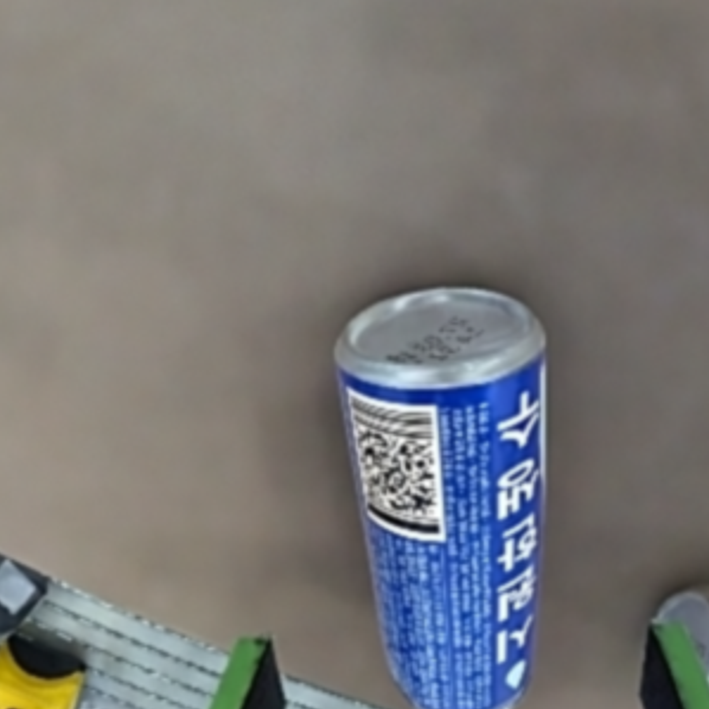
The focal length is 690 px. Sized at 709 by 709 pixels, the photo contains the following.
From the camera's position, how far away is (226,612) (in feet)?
0.854

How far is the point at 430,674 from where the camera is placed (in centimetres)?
19.1

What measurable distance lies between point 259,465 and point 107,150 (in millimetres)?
112

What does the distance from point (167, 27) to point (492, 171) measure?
9.5cm

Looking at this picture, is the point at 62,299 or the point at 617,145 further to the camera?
the point at 62,299

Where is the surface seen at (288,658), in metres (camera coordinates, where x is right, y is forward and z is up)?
(-0.030, 0.269, -0.126)

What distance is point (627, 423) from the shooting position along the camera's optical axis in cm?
20.4

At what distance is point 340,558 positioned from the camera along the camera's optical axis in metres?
0.241

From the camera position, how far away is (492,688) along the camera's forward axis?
0.192 m

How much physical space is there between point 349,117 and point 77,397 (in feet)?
0.417

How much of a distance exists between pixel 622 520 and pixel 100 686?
45.7 cm

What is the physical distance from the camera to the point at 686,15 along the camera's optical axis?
0.495 ft

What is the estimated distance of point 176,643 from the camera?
0.453 meters

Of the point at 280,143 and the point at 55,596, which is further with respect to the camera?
the point at 55,596

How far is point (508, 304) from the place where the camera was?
0.178 m

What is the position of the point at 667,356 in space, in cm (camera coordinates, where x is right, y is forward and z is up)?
(9.4, 19.3, 0.2)
